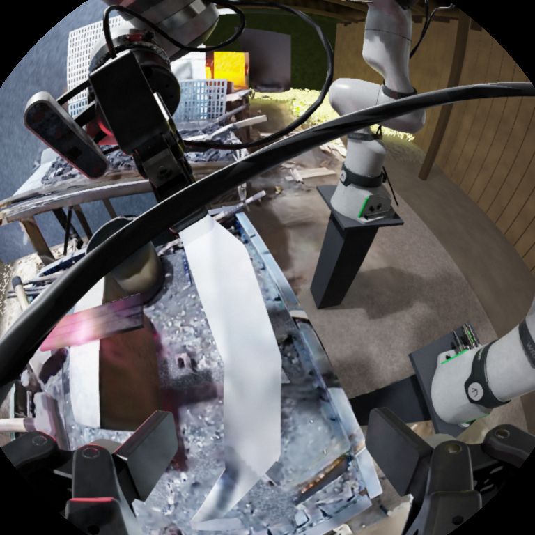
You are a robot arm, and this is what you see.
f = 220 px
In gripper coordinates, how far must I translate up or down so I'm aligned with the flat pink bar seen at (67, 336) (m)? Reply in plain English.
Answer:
The up/down offset of the flat pink bar seen at (67, 336) from the tool axis, in the end effector's frame, is 0.024 meters down.
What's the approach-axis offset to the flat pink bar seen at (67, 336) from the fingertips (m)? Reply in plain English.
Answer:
The remaining forward travel before the fingers are even with the flat pink bar seen at (67, 336) is 0.188 meters.
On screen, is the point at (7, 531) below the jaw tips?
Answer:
Yes.
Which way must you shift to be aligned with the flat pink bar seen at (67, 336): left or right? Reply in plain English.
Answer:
The lateral correction needed for the flat pink bar seen at (67, 336) is to the left.
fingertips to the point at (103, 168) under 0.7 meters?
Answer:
Yes.
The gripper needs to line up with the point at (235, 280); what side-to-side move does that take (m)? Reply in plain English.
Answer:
Lining my fingers up with the point at (235, 280) takes a sideways move of 0.017 meters left.
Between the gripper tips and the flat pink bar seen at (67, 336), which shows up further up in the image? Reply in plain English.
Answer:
The flat pink bar seen at (67, 336) is further up in the image.
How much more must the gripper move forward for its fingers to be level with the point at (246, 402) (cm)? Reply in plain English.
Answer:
Along the gripper's pointing direction, the point at (246, 402) lies ahead of the fingertips by 1.3 centimeters.
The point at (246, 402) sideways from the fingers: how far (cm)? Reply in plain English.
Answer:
The left/right gap between the gripper fingers and the point at (246, 402) measures 1.3 centimeters left.
